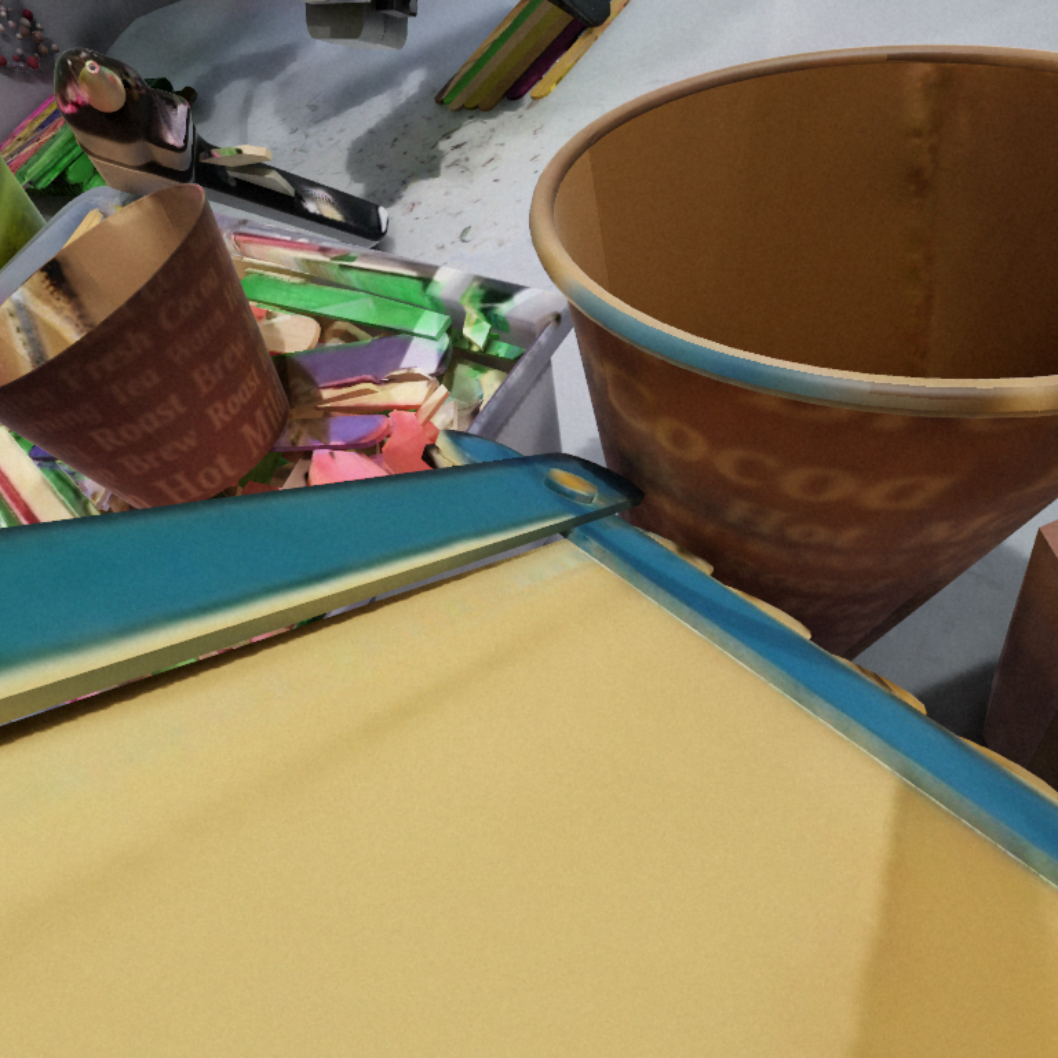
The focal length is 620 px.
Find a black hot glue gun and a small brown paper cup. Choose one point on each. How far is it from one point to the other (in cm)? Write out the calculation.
Black hot glue gun: at (146, 127), depth ~ 20.8 cm
Small brown paper cup: at (141, 334), depth ~ 12.6 cm
Difference in the image plane ~ 10.6 cm
Depth difference = 20.8 - 12.6 = 8.2 cm
Distance = sqrt(difference in the image plane**2 + depth difference**2) = sqrt(10.6**2 + 8.2**2) = 13.4 cm
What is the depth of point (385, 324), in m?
0.17
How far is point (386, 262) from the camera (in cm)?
17.9
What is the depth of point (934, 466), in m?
0.06
